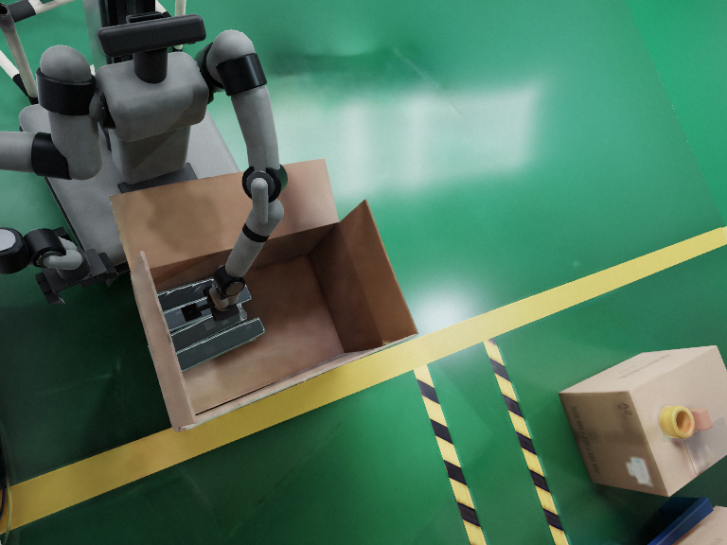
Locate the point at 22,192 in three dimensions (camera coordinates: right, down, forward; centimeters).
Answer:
(-96.6, -22.6, 135.7)

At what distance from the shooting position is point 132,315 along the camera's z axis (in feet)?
4.560

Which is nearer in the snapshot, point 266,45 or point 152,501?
point 152,501

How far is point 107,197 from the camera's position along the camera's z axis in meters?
1.257

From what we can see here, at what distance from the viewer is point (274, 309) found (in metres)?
1.538

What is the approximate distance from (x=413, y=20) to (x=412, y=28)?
0.161 ft

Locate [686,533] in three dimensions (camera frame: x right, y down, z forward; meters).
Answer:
(1.238, 0.998, 1.808)

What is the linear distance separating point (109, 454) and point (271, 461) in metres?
0.440

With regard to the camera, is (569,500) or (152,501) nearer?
(152,501)

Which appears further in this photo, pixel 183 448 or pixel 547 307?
pixel 547 307

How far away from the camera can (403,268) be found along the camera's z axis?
1.790 meters

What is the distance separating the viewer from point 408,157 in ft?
6.329

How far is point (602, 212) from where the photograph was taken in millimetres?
2315

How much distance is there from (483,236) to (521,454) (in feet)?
2.845

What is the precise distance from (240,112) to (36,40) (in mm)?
988

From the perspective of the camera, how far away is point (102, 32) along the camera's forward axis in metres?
0.776

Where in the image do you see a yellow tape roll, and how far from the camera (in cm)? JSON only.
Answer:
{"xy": [682, 413], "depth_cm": 165.6}

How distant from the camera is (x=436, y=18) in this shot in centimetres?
219.4
